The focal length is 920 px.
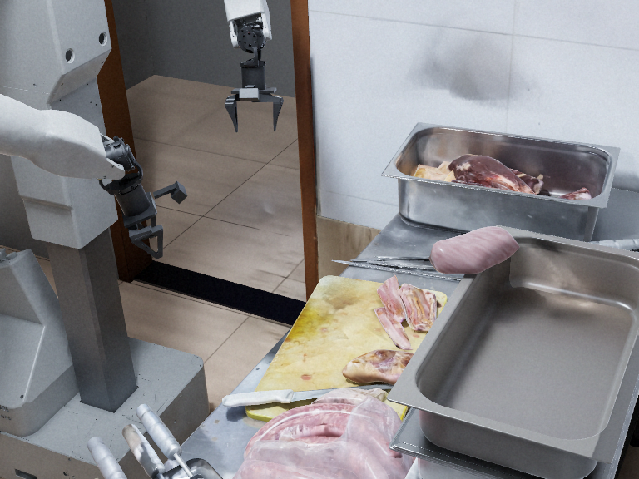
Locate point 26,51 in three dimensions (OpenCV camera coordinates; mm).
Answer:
(-641, -410, 2010)

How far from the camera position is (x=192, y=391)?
2703mm

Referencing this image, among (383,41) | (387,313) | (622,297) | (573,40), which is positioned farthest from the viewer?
(383,41)

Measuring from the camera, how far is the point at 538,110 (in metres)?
2.459

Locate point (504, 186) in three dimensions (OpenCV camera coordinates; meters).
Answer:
(0.444, -0.127, 2.207)

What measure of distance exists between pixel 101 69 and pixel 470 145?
55.94 inches

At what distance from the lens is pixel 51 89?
2.033 m

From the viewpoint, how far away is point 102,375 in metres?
2.510

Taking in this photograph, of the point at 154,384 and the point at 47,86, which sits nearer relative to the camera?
the point at 47,86

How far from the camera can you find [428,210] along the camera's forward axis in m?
2.265

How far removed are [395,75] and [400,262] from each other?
697mm

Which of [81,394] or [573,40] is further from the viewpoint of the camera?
[81,394]

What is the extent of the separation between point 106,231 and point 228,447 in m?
0.906

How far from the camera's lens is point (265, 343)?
3239 mm

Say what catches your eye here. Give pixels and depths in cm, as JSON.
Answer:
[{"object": "skewer", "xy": [142, 412], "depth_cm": 159.4}, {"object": "pink meat strip", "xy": [388, 327], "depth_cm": 191.5}, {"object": "steel pan", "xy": [553, 364], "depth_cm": 152.2}, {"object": "long knife", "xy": [287, 396], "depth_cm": 171.8}]

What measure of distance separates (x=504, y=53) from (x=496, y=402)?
125.1cm

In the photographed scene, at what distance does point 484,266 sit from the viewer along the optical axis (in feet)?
5.178

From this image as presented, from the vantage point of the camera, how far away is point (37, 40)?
1.981 metres
